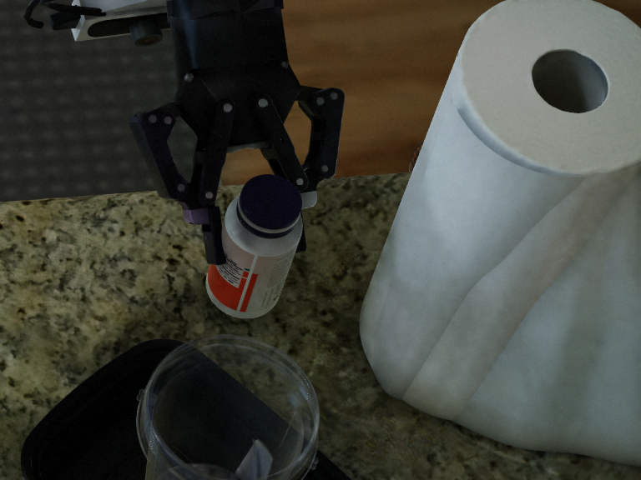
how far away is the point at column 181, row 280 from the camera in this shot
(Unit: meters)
The point at column 181, row 280 sits about 1.71m away.
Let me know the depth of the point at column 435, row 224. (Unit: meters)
The depth is 1.54m.
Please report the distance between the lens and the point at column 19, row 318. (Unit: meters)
I'd say 1.67m.
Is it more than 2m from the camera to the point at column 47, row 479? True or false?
False.
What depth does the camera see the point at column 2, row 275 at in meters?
The point at column 2, row 275 sits about 1.68m away.
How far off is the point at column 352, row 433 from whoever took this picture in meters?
Its depth is about 1.66m.
